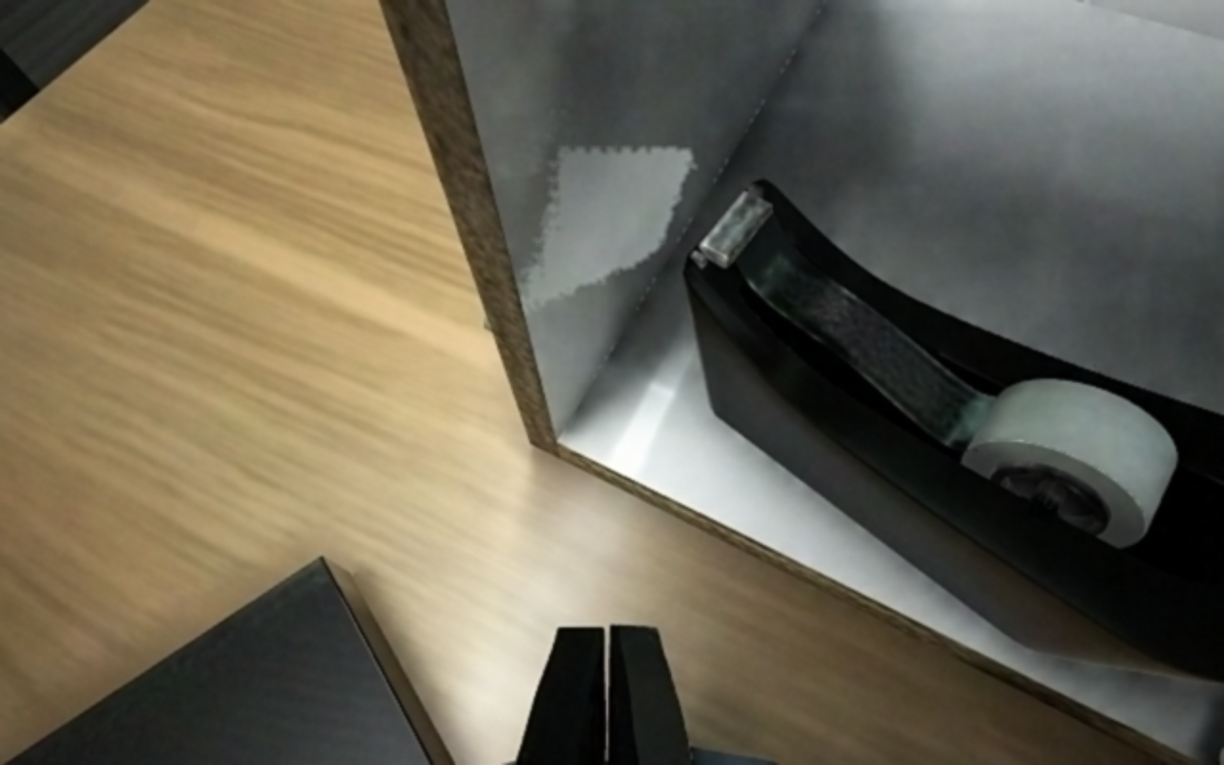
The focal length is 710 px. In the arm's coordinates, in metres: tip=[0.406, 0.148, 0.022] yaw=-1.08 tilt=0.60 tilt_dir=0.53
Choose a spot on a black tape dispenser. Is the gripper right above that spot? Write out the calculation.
Black tape dispenser: pixel (1014, 438)
Spot straight below the gripper: (620, 718)
Gap right in the image ≈ 0.090 m
Gap up in the image ≈ 0.054 m
Image right, in the arm's axes = (cos(yaw), sin(yaw)) = (cos(-1.08), sin(-1.08)) = (0.471, -0.882)
Image up, in the arm's axes = (-sin(yaw), cos(yaw)) = (0.882, 0.471)
Move = gap right * image right + gap up * image up = 0.090 * (0.471, -0.882) + 0.054 * (0.882, 0.471) = (0.090, -0.054) m
Target = tip + move = (0.406, 0.148) + (0.090, -0.054) = (0.496, 0.094) m
Length of the move = sqrt(0.090^2 + (-0.054)^2) = 0.105 m
Lined up (within 0.02 m)? 0.105 >= 0.02, so no
